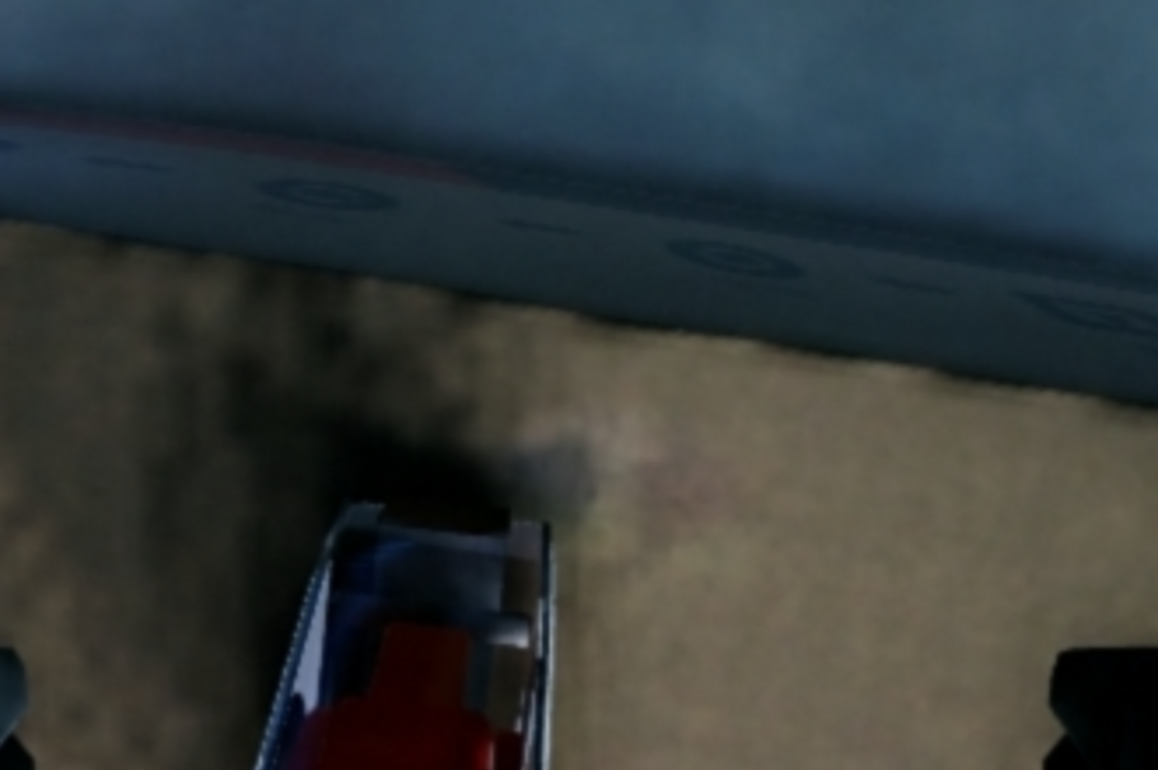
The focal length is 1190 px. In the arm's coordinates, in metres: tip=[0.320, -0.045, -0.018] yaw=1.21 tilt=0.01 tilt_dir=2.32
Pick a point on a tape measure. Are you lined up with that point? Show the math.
Tape measure: at (362, 712)
Spot straight below the gripper: (538, 506)
Error right in the image ≈ -0.016 m
Error up in the image ≈ -0.006 m
Image right, in the arm's axes = (cos(yaw), sin(yaw)) = (cos(1.21), sin(1.21)) = (0.353, 0.936)
Image up, in the arm's axes = (-sin(yaw), cos(yaw)) = (-0.936, 0.353)
Move = error right × image right + error up × image up = -0.016 × (0.353, 0.936) + (-0.006) × (-0.936, 0.353) = (0.000, -0.017) m
Goal = tip + move = (0.320, -0.045) + (0.000, -0.017) = (0.320, -0.062) m
Distance to move = √(0.000² + (-0.017)²) = 0.017 m
Lined up (within 0.02 m)? 0.017 < 0.02, so yes
